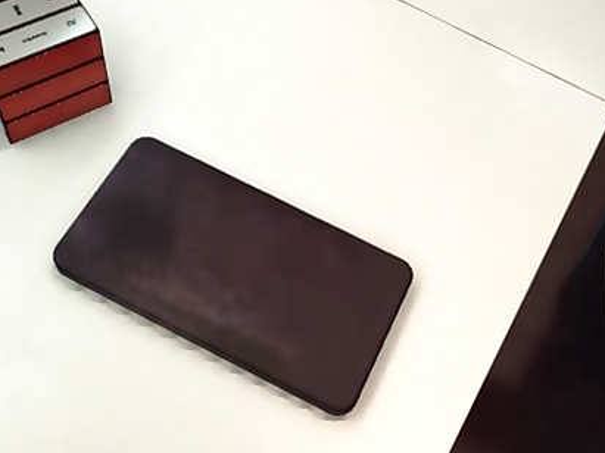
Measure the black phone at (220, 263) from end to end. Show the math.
Actual size ≈ 15.9 cm
Opposite edges: (90, 198), (384, 345)
Apparent size = √((384 − 90)² + (345 − 198)²) = 329 px
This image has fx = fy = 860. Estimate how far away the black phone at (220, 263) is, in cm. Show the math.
Distance from the camera = focal length × actual size / apparent size = 860 × 15.9 / 329 = 41.6 cm
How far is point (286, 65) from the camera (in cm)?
48.7
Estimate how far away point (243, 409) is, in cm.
38.7
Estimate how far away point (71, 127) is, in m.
0.451
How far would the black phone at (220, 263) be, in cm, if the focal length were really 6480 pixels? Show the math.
Distance from the camera = focal length × actual size / apparent size = 6480 × 15.9 / 329 = 313.2 cm
